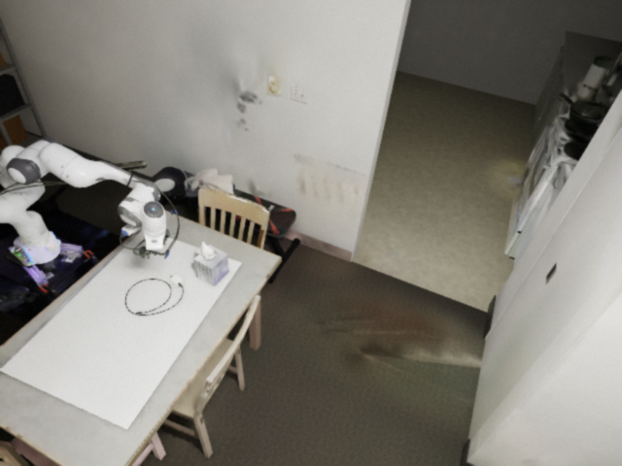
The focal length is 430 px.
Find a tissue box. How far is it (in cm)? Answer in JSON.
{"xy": [218, 268], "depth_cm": 199.4}
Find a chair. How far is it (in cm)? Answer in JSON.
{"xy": [192, 403], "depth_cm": 193.3}
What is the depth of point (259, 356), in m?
2.627
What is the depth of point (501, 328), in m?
2.497
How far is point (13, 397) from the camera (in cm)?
159.1
